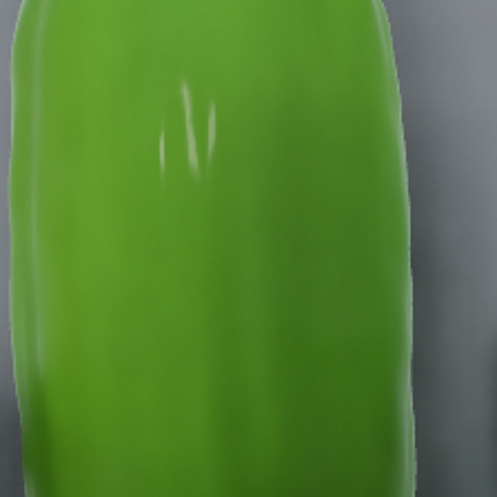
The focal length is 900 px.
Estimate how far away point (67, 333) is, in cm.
9.2
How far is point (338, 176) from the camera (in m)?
0.092
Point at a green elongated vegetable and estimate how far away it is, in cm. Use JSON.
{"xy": [256, 69], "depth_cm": 8.8}
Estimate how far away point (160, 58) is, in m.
0.088
